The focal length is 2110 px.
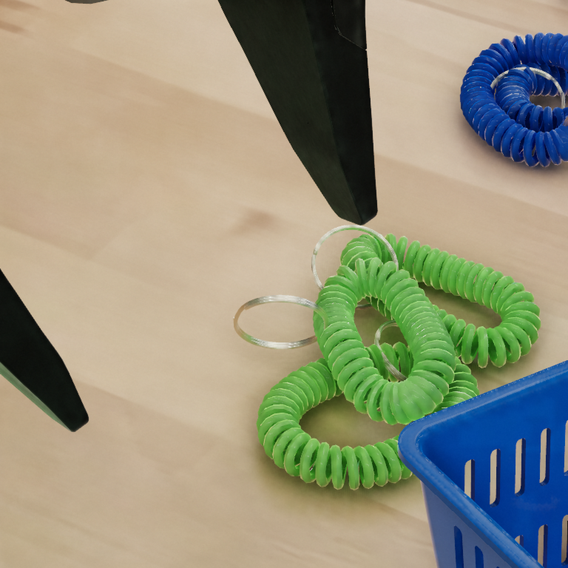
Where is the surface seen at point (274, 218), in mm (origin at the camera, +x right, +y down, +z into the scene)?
(-3, -19, 613)

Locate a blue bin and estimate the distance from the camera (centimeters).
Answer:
(447,451), 45.0 centimeters

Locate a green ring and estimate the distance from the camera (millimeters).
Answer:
[410,299], 550 millimeters

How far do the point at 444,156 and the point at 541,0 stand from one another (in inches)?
4.42

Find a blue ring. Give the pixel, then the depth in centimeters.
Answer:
[554,142], 63.7 centimeters

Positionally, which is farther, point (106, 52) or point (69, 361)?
point (106, 52)

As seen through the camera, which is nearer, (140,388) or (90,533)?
(90,533)

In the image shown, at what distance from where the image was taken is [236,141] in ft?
2.119

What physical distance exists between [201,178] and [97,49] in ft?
0.269

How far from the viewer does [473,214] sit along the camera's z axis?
62.1 centimetres

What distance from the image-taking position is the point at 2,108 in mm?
654

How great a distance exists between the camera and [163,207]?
61.4cm

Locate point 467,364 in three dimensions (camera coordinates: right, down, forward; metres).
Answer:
(0.049, 0.021, 0.562)

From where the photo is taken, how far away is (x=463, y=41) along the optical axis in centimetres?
70.5

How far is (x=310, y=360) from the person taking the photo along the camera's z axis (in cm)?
55.9

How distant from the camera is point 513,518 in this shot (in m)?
0.471

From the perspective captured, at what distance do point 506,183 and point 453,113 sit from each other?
0.042 metres

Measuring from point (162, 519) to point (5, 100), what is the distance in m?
0.198

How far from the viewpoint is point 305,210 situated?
2.026ft

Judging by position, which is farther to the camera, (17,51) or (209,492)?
(17,51)
